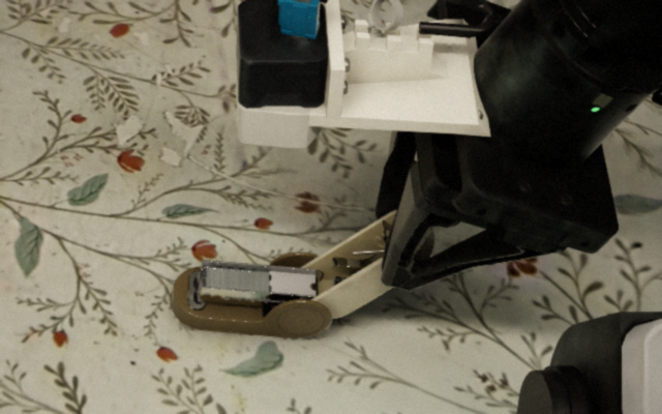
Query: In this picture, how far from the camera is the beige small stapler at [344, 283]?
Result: 28.3 inches
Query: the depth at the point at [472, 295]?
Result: 30.8 inches
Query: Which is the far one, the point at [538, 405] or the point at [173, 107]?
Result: the point at [173, 107]
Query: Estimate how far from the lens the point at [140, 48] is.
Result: 32.7 inches
